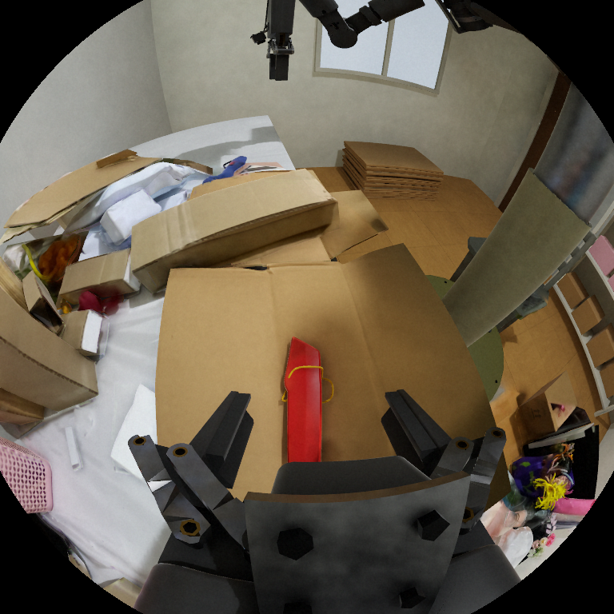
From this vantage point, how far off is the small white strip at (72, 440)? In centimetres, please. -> 15.8 centimetres
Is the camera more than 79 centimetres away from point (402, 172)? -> yes
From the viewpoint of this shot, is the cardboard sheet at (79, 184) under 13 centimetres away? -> no
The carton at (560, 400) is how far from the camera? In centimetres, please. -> 64.4 centimetres
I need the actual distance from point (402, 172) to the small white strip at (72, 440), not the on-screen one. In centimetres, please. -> 212.7 centimetres
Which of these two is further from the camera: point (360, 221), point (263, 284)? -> point (360, 221)
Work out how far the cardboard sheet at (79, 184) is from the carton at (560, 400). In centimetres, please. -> 185.3 centimetres
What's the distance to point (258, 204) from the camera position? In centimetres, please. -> 27.9 centimetres
